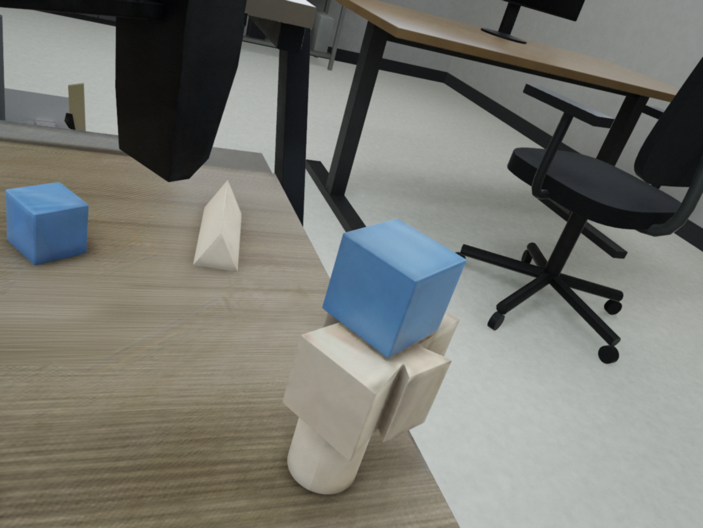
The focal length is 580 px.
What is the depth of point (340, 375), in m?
0.177
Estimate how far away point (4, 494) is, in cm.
19.5
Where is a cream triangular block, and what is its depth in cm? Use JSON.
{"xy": [223, 230], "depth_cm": 34.6}
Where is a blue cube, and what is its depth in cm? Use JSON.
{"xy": [385, 288], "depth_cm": 17.7}
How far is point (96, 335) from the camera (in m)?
0.273
